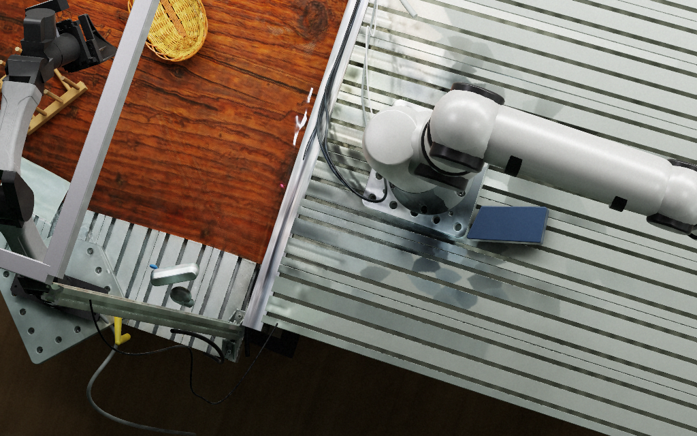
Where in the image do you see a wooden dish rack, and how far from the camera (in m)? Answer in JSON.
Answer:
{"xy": [68, 96], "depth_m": 4.640}

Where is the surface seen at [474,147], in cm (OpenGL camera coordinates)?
(20.0, 11.2, -359.5)

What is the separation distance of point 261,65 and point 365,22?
0.243 metres

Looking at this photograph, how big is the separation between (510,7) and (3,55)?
1080mm

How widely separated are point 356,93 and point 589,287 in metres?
0.601

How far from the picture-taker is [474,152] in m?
3.604

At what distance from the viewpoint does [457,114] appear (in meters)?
3.588

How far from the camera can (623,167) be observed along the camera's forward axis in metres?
3.590

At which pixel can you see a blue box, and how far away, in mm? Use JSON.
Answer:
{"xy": [492, 227], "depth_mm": 4309}

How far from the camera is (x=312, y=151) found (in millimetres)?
4449

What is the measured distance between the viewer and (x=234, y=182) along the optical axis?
14.934ft

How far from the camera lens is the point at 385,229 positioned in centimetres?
439.4

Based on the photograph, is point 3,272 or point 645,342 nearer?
point 645,342

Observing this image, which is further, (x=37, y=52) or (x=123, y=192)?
(x=123, y=192)

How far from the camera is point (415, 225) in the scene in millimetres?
4382

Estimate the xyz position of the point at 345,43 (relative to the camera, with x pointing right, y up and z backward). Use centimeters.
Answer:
(-0.6, 34.5, -446.3)

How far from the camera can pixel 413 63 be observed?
442.9 cm

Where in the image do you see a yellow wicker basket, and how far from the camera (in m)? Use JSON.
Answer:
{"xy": [173, 48], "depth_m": 4.610}

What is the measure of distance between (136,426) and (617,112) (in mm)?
1245

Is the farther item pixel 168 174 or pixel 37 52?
pixel 168 174
